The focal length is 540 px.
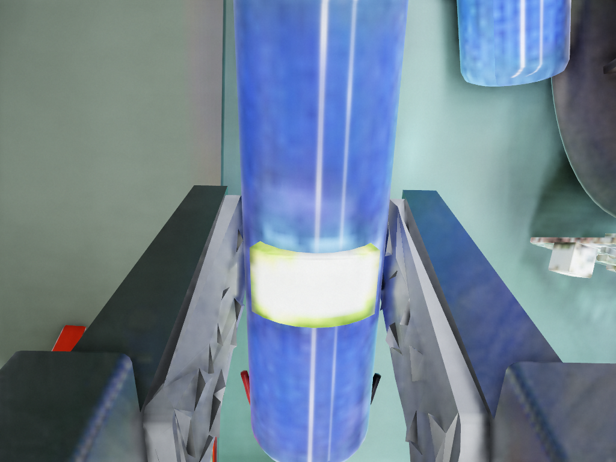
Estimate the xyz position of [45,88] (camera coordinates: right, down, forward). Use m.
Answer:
(-0.417, -0.227, 0.855)

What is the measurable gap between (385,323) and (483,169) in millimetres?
57

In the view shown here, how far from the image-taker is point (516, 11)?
0.08m

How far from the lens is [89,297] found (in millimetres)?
1017

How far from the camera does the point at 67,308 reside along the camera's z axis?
1030 millimetres

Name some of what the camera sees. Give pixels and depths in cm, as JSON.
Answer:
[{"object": "blue battery cylinder", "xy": [317, 198], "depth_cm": 5.5}]

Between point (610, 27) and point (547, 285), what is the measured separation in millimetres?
55

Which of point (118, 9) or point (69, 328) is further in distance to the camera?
point (69, 328)

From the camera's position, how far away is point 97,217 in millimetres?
947

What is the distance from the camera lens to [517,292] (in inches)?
4.79

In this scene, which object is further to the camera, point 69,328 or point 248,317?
point 69,328

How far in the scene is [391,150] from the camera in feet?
0.19

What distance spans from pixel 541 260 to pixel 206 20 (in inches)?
30.89

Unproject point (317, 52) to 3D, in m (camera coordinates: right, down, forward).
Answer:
(0.001, -0.016, 0.048)

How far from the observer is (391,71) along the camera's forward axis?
5.2cm

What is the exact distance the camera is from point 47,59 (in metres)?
0.84

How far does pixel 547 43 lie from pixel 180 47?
2.670ft

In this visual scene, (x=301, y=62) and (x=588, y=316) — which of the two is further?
(x=588, y=316)
